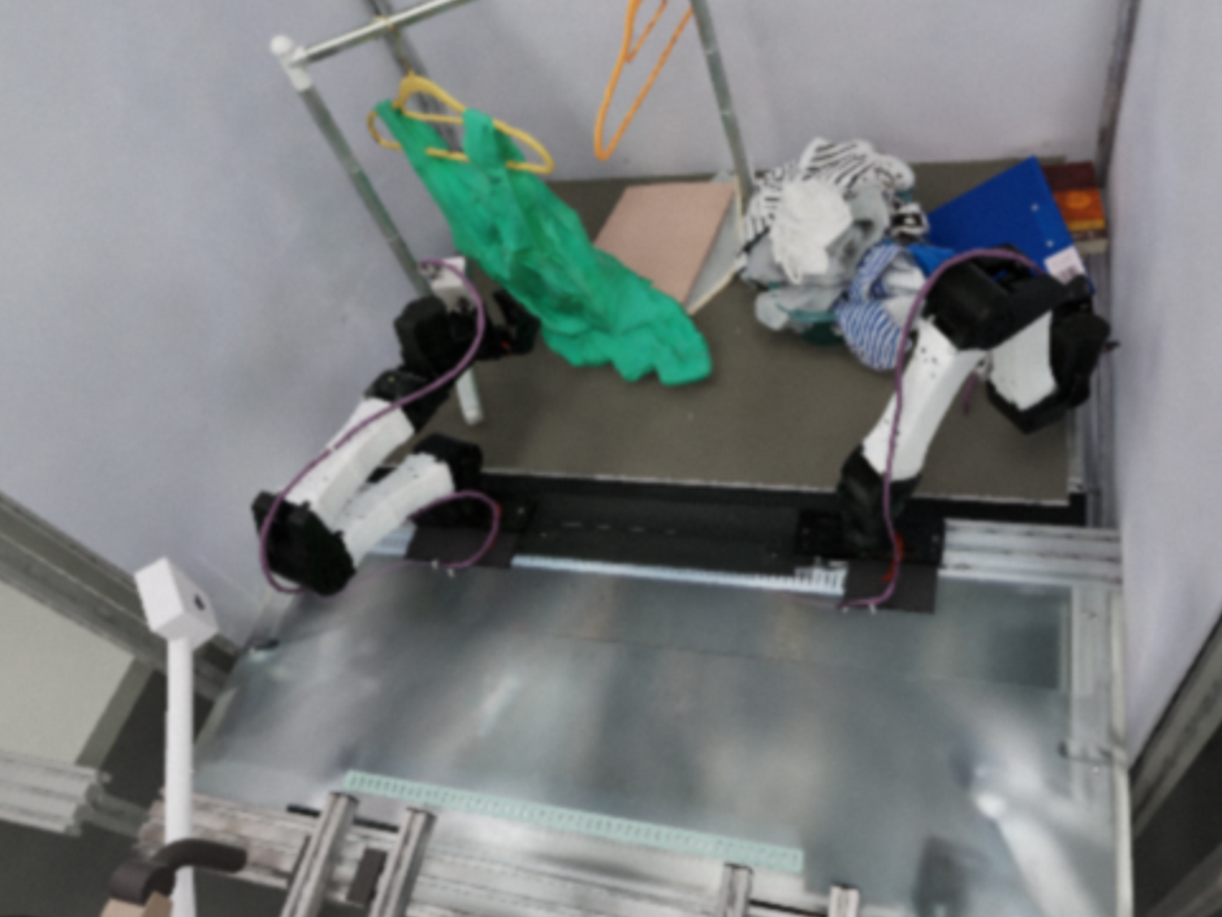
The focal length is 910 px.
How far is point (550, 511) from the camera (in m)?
1.40
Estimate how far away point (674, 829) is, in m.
1.08
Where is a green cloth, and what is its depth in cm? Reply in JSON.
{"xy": [567, 275], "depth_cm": 141.3}
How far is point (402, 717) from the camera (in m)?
1.25
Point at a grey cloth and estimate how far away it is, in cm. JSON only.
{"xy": [760, 262], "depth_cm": 144.5}
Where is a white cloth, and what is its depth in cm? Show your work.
Location: (804, 255)
Endpoints: (784, 269), (830, 182)
Span in pixels = √((830 − 784)² + (269 − 182)²) = 98 px
Real span ≈ 15.6 cm
Depth = focal length × real span ÷ span in pixels = 910 × 15.6 ÷ 98 = 144.9 cm
